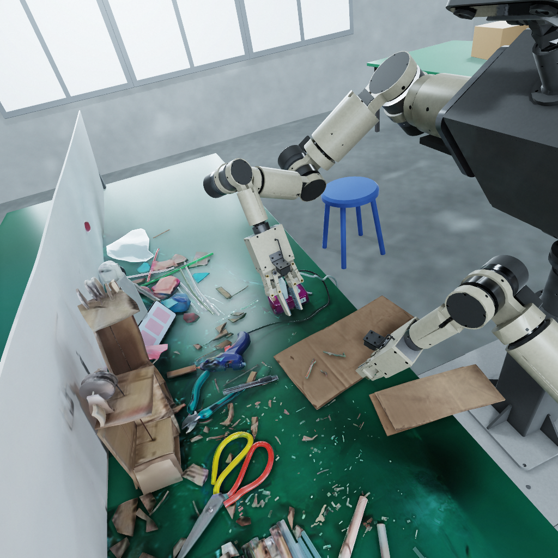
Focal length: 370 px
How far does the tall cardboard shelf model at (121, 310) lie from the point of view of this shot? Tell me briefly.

Maybe 0.642 metres.

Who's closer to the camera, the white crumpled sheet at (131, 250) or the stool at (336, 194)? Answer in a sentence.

The white crumpled sheet sits closer.

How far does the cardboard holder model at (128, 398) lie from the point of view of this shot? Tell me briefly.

0.592 metres, roughly.

